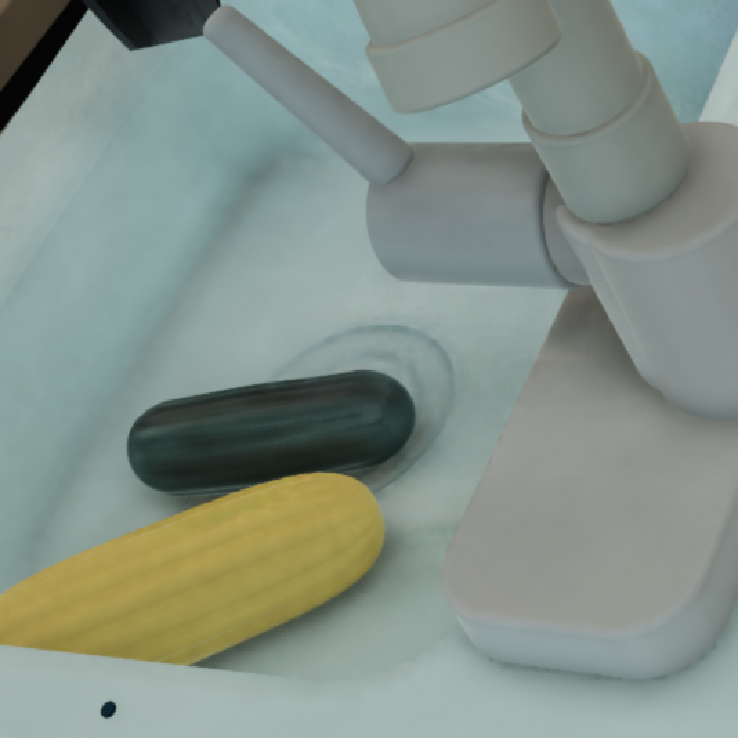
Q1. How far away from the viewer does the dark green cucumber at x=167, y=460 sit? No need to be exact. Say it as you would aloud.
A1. Fifty centimetres

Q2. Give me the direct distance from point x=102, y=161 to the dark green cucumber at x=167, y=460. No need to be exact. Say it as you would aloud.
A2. Nine centimetres

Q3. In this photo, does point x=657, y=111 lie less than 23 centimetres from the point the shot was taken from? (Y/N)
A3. N

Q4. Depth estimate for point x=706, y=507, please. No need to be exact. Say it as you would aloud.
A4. Thirty-five centimetres

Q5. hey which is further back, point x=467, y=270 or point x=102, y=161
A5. Point x=102, y=161

